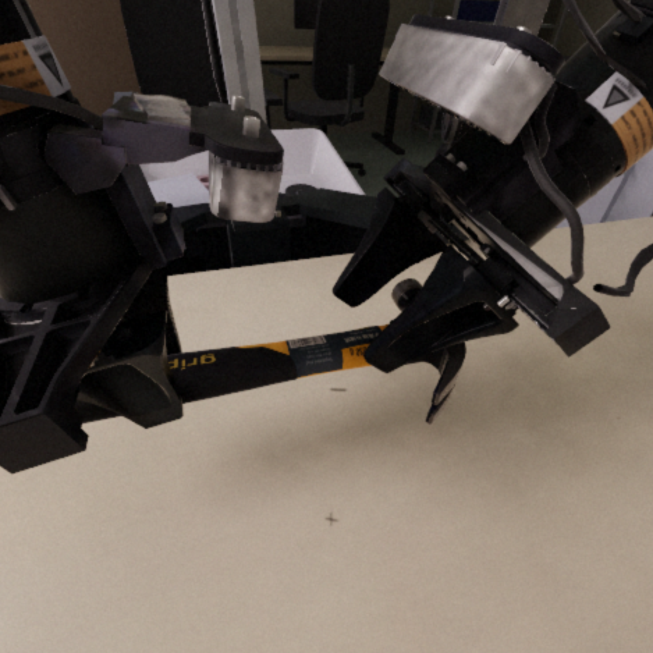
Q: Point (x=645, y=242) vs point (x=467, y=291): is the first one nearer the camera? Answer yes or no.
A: no
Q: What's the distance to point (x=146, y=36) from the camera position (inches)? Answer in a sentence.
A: Point (x=146, y=36) is at a depth of 60.2 in.
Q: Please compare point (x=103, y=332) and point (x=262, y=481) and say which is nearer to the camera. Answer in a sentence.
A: Point (x=103, y=332) and point (x=262, y=481) differ in depth, and the closer of them is point (x=103, y=332).
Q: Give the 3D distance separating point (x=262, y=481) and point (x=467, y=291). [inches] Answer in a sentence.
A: Going straight from point (x=262, y=481) to point (x=467, y=291) covers 7.8 in.
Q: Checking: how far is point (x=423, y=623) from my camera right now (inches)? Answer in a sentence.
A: Relative to the camera, point (x=423, y=623) sits at a depth of 8.7 in.
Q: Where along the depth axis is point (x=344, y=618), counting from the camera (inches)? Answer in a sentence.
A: The camera sees point (x=344, y=618) at a depth of 8.7 in.
